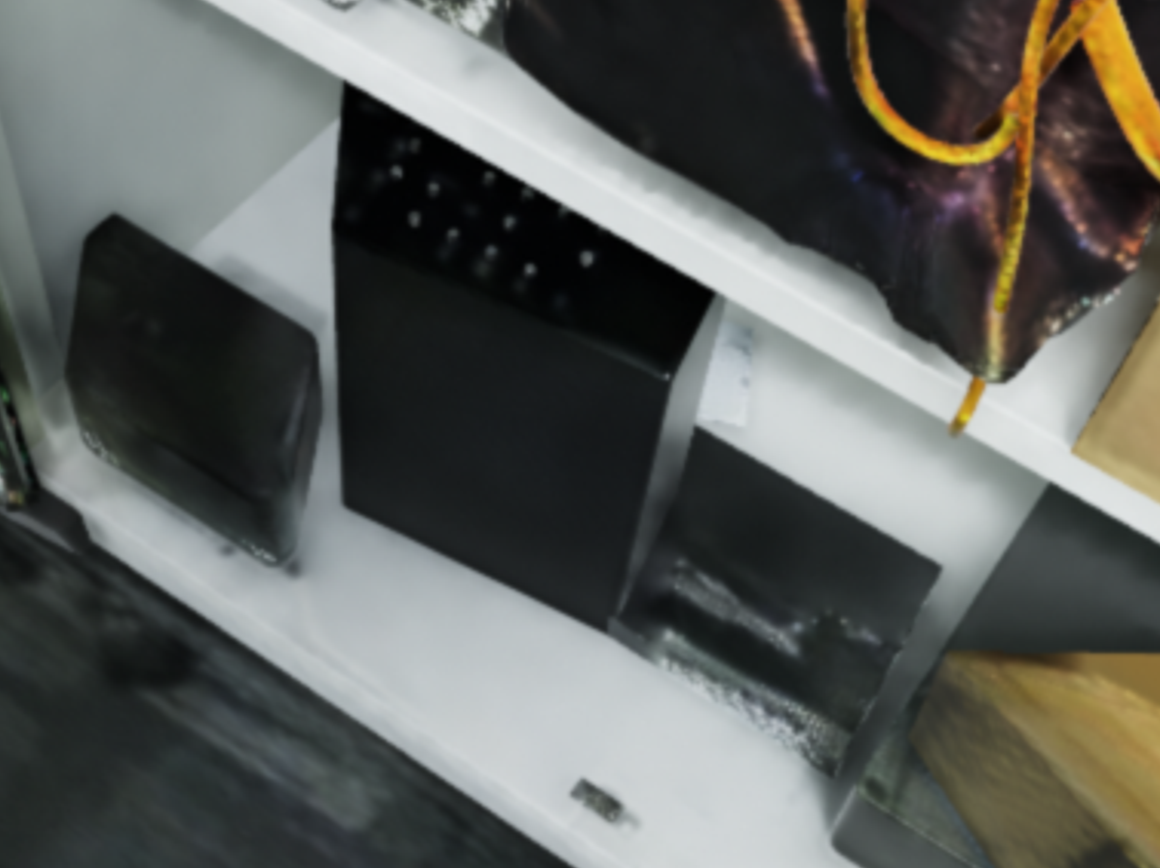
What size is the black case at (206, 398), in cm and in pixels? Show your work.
Actual span ~ 15.3 cm
Edge pixels: (71, 315), (312, 463)
Apparent span = sqrt((312 - 71)**2 + (463 - 315)**2) = 283 px
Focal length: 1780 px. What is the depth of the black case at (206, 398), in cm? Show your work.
Distance from the camera = focal length * actual span / apparent span = 1780 * 15.3 / 283 = 96.2 cm
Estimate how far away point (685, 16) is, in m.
0.467
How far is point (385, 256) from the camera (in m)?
0.811
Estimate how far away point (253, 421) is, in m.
0.942
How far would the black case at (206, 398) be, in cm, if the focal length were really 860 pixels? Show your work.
Distance from the camera = focal length * actual span / apparent span = 860 * 15.3 / 283 = 46.5 cm
